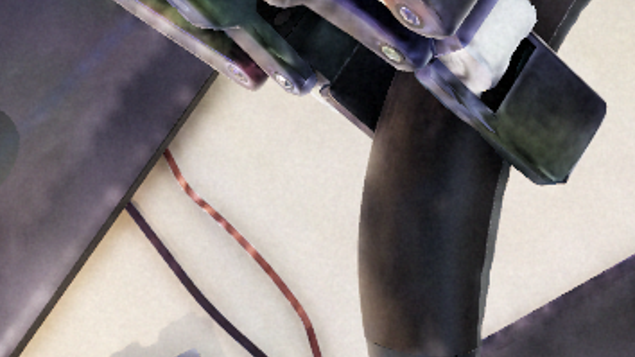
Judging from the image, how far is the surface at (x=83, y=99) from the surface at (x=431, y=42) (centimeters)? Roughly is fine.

approximately 43 centimeters

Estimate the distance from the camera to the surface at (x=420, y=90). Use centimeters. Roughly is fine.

approximately 24 centimeters

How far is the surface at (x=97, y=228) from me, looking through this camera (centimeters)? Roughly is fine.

approximately 58 centimeters

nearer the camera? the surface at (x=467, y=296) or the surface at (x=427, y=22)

the surface at (x=427, y=22)

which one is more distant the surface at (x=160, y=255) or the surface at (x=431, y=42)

the surface at (x=160, y=255)

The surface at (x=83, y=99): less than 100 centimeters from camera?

yep

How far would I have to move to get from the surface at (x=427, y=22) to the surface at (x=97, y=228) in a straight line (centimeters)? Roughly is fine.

approximately 41 centimeters

